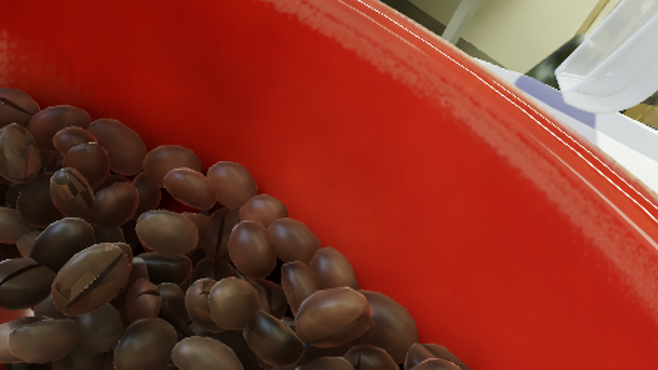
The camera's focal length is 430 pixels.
please estimate depth for the translucent container at column 649, row 25
Give it in millimeters.
~69 mm
Which is the far one, the surface at column 633, row 133 or the surface at column 354, row 278?
The surface at column 633, row 133
Which one is less deep in the scene, the surface at column 312, row 278 or the surface at column 527, row 79?
The surface at column 312, row 278
Can you tell how far the surface at column 268, row 326 is from the camera? Give it in millimeters.
~54 mm
how far away is the surface at column 225, row 11 from the camera in this shot
Give it in millimeters.
~68 mm
